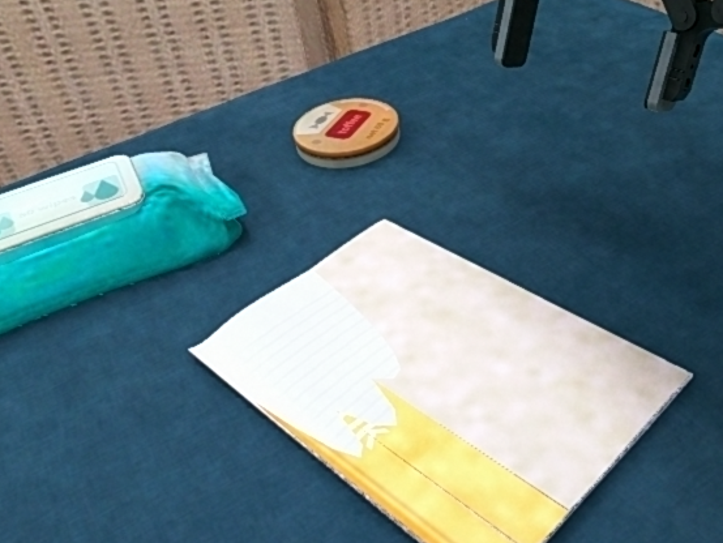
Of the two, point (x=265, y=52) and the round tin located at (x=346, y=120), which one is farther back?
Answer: point (x=265, y=52)
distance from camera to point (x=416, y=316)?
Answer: 42.1cm
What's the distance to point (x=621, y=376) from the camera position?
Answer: 36.8cm
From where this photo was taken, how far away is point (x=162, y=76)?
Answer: 104.1cm
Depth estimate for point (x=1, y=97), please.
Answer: 98.3cm
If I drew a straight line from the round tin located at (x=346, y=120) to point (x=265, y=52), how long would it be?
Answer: 54.3cm
